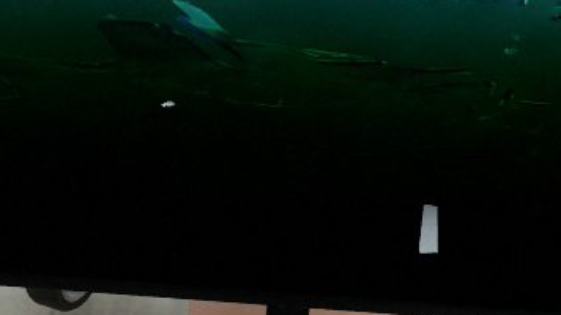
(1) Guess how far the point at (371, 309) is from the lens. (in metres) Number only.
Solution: 3.4
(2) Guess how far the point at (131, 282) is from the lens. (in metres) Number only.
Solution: 3.4
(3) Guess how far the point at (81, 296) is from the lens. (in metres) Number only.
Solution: 4.5
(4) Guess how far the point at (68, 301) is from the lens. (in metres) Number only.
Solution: 4.5
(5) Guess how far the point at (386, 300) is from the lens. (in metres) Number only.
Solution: 3.4
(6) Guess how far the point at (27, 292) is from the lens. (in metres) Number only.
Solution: 4.5
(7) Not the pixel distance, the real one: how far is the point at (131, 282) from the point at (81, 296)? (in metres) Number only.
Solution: 1.2
